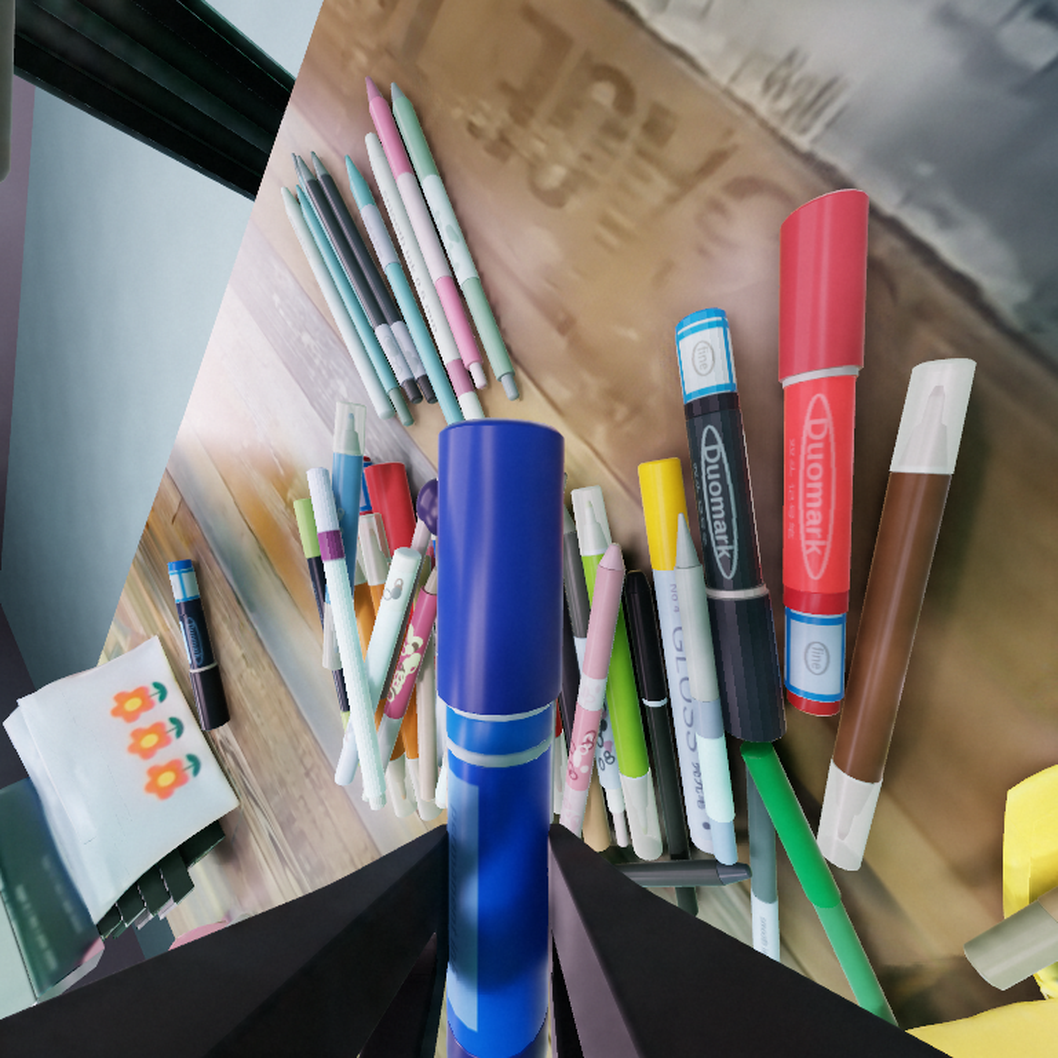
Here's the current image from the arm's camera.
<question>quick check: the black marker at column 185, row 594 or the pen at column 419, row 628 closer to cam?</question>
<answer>pen</answer>
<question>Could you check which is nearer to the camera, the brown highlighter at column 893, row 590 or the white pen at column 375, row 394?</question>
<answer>brown highlighter</answer>
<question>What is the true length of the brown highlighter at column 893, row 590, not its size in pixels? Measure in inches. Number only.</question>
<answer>6.0</answer>
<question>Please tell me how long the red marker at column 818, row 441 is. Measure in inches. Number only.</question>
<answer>5.7</answer>
